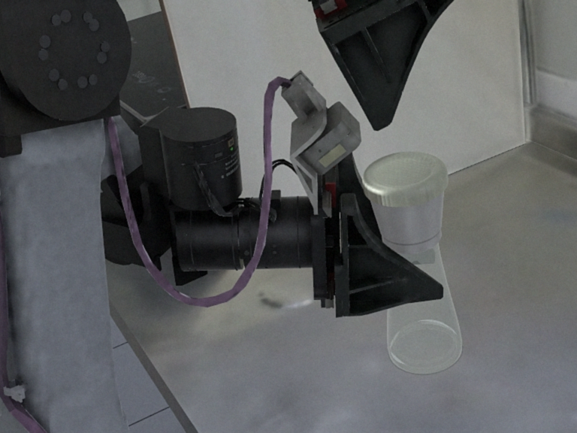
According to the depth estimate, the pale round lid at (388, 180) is twenty-five inches from the camera.
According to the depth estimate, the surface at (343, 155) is twenty-four inches from the camera.
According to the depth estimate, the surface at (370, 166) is twenty-six inches from the camera.
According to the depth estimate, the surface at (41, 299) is seventeen inches from the camera.
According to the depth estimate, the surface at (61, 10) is fifteen inches from the camera.
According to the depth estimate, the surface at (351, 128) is twenty-four inches from the camera.
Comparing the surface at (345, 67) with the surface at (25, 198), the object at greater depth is the surface at (345, 67).
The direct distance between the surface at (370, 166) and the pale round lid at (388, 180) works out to one inch.
